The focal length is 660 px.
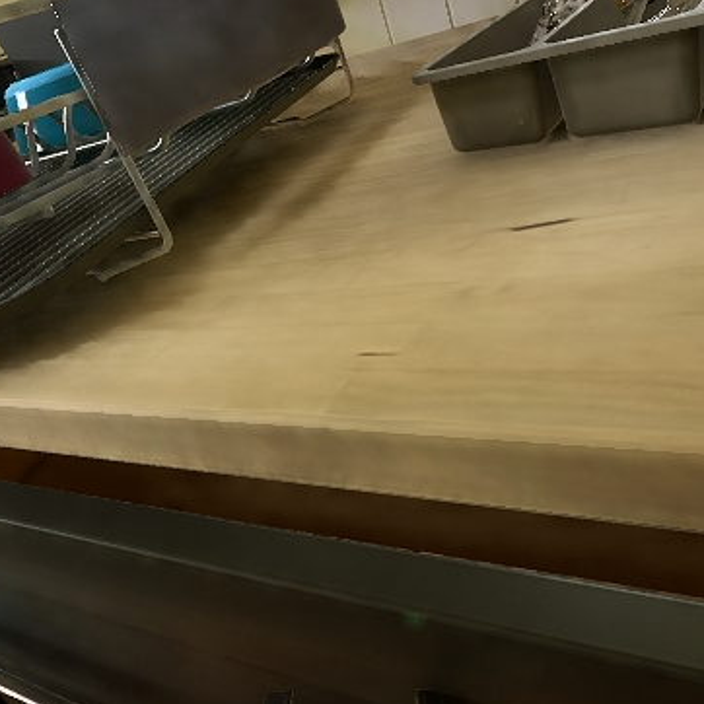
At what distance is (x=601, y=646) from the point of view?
0.496 feet

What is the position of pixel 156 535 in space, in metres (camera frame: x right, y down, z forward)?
(-0.067, 0.062, 0.231)

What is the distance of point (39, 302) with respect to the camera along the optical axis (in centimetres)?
25.5

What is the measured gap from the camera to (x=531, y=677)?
0.166 metres

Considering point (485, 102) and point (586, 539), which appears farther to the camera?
point (586, 539)

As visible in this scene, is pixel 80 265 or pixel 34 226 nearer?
pixel 80 265

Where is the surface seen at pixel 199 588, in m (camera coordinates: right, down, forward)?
(-0.050, 0.076, 0.221)

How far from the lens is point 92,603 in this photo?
27.6 centimetres

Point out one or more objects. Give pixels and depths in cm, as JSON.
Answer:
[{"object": "dish rack", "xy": [183, 24], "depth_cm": 30.5}, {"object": "fork", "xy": [541, 32], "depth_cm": 35.1}]

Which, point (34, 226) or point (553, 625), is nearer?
point (553, 625)

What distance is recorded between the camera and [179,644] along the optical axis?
0.849 ft

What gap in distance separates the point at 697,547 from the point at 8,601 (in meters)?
0.352

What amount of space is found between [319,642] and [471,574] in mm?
56

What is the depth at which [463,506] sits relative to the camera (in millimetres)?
436

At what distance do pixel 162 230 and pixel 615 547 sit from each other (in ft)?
0.970

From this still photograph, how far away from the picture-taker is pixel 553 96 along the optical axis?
290 millimetres

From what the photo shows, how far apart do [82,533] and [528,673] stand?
160 mm

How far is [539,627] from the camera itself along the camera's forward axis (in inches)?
6.29
